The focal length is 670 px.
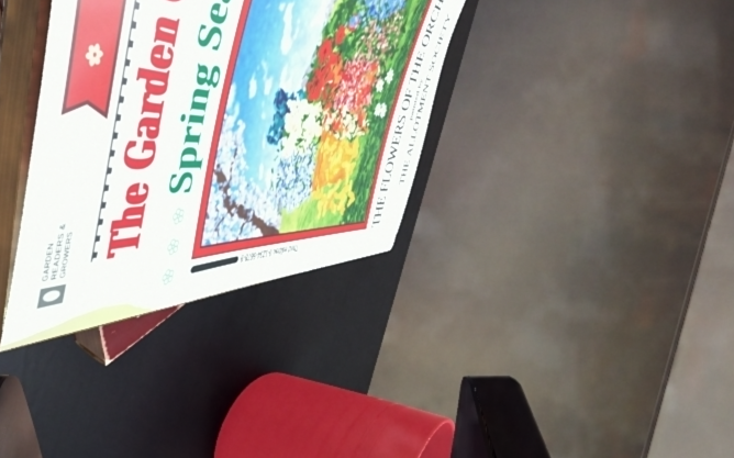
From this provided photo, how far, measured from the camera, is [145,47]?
0.445 feet

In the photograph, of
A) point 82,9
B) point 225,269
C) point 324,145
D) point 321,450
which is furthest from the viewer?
point 321,450

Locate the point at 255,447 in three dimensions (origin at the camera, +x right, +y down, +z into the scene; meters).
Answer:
(-0.045, 0.087, 0.265)

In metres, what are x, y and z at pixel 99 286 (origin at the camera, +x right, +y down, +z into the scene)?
(-0.059, 0.013, 0.145)

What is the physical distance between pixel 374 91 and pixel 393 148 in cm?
3.4

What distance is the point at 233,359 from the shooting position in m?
0.278

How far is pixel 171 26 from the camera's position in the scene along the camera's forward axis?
5.55 inches

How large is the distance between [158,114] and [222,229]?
44 mm

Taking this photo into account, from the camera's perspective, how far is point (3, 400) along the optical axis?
3.06 inches

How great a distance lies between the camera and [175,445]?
255 mm

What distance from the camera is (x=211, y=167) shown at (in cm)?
17.0

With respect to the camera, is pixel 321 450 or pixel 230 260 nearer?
pixel 230 260

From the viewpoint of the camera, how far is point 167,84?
5.72 inches

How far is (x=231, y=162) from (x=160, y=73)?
0.039m

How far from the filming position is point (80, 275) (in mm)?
139

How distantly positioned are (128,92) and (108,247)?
0.034 m

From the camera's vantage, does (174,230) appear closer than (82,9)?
No
